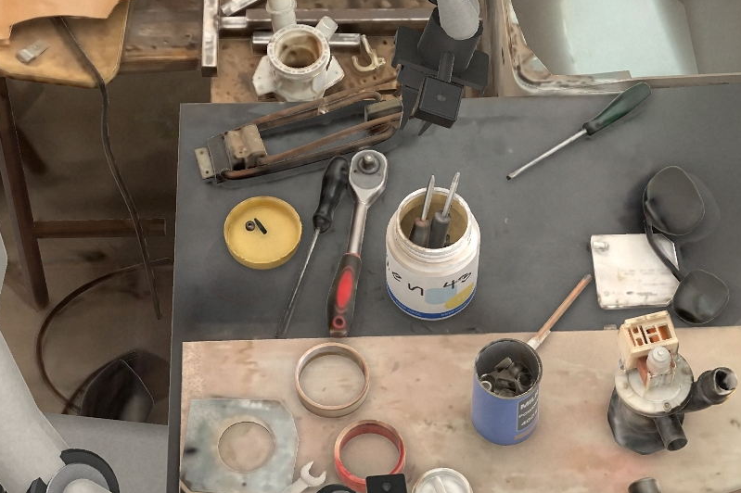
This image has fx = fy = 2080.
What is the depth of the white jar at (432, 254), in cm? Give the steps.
Real span: about 10.3 cm
Opposite edges: (385, 250), (478, 258)
Span in the image = sqrt((478 - 385)^2 + (258 - 250)^2) = 93 px
Distance from the camera = focal length * real span / span in the image = 2080 * 10.3 / 93 = 230.4 cm
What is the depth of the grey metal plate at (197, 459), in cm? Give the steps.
Real span: about 12.7 cm
Opposite edges: (184, 441), (297, 450)
Span in the image = sqrt((297 - 184)^2 + (450 - 441)^2) = 113 px
Distance from the camera = focal length * real span / span in the image = 2080 * 12.7 / 113 = 233.8 cm
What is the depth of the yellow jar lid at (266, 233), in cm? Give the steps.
Real span: about 9.2 cm
Opposite edges: (223, 233), (301, 233)
Span in the image = 301 - 223 = 78 px
Distance from the camera = focal length * real span / span in the image = 2080 * 9.2 / 78 = 245.3 cm
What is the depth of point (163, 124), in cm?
350.9
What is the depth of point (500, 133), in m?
2.52
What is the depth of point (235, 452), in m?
2.32
